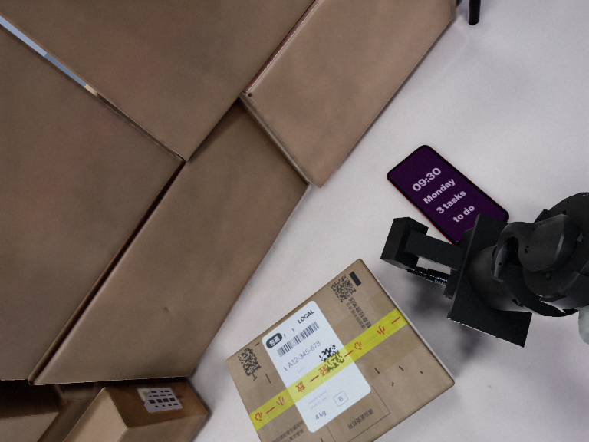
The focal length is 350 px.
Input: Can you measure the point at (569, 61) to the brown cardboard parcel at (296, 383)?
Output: 21.5 in
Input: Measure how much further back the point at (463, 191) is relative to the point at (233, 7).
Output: 6.3 in
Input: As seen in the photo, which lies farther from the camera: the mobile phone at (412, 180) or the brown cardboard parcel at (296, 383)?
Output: The mobile phone
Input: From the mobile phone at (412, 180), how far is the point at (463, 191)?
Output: 2.7 in
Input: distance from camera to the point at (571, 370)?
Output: 14.4 in
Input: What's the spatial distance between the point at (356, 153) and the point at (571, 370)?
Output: 14.9 in
